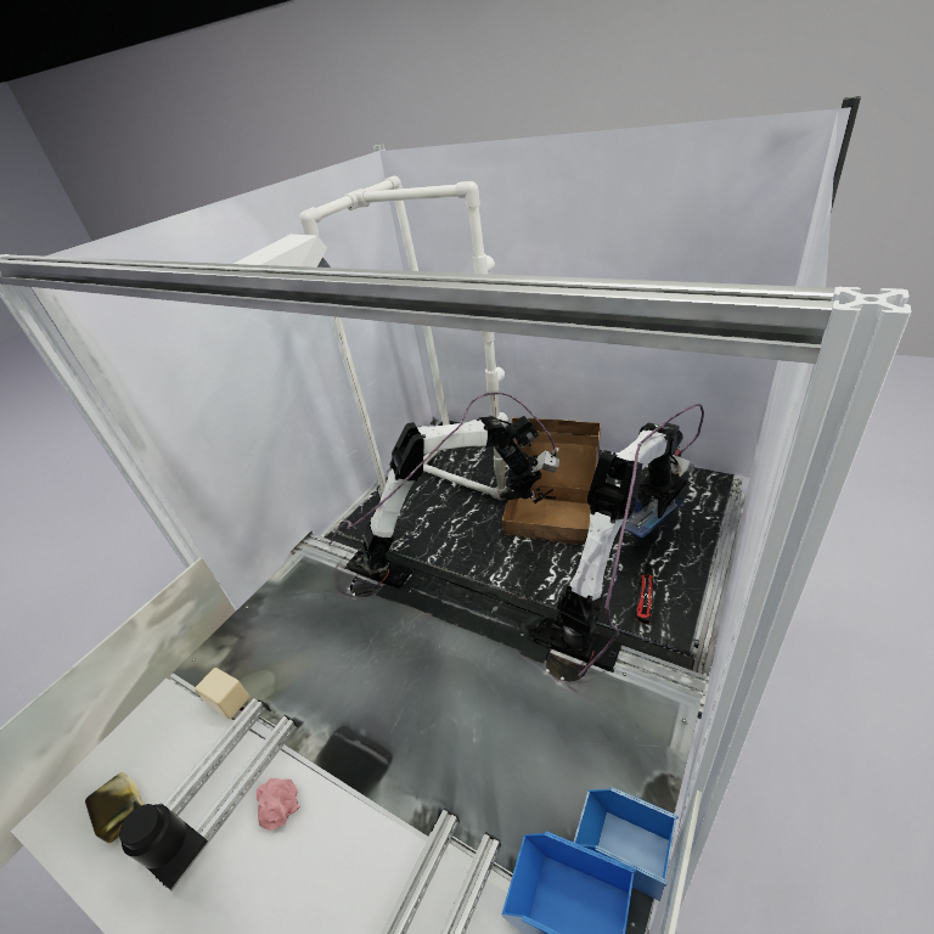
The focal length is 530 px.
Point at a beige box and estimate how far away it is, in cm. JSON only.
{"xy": [225, 687], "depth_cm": 122.8}
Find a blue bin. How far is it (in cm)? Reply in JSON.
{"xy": [564, 882], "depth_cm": 91.3}
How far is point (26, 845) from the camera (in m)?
1.082
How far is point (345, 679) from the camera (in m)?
1.290
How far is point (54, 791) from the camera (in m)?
1.166
